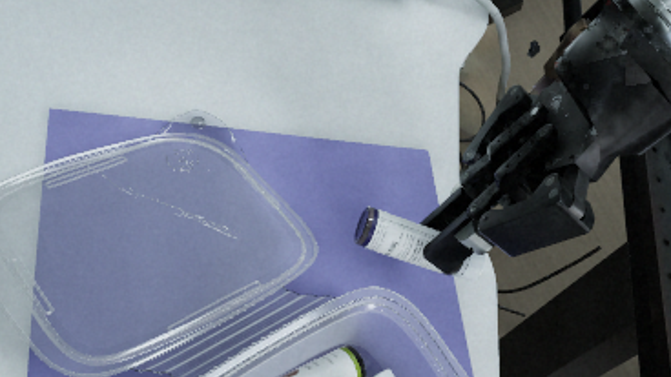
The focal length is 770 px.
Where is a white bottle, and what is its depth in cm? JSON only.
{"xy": [398, 237], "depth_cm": 44.6}
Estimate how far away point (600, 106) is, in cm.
38.3
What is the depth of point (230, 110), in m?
0.528
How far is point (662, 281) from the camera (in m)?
0.567
